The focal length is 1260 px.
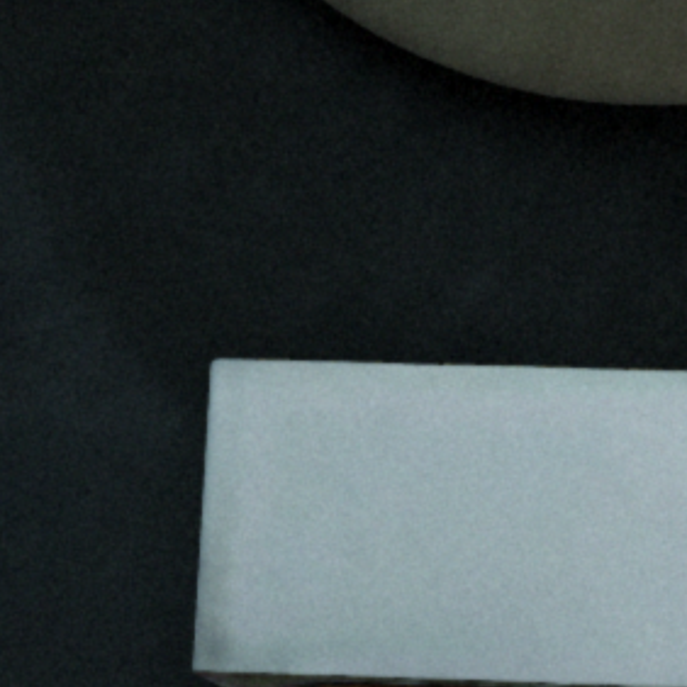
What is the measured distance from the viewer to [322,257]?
129 millimetres

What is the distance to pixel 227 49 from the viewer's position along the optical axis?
0.14 m

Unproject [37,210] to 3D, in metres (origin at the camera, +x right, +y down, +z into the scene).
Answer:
(-0.031, -0.013, 0.131)

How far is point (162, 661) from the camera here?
0.380ft

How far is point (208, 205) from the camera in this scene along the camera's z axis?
131 mm

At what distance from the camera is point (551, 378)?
85 millimetres

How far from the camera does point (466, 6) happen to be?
112 millimetres

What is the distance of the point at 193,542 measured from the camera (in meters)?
0.12

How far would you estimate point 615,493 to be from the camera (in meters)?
0.08

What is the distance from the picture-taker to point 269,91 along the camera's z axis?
135mm
